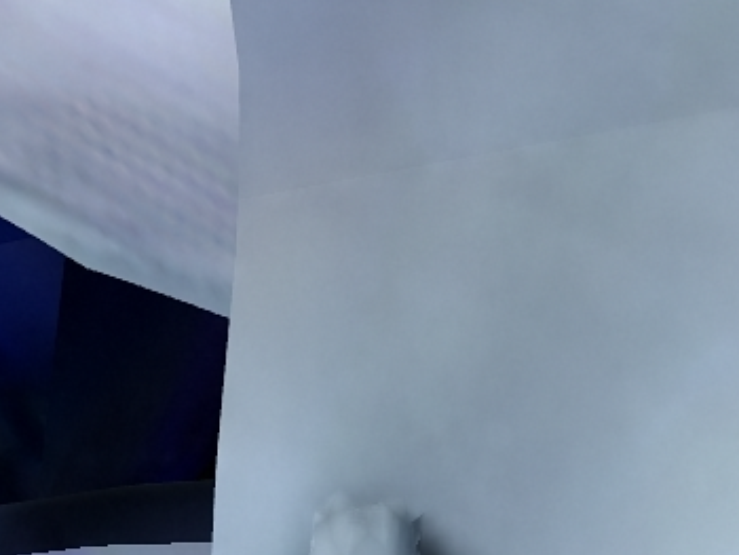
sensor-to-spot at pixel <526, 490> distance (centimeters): 10
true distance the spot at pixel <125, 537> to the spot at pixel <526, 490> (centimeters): 35
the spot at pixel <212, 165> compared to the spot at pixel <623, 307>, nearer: spot at pixel <623, 307>
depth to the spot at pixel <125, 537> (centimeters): 43
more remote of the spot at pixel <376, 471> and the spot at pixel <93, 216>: spot at pixel <93, 216>
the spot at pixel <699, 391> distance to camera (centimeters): 10
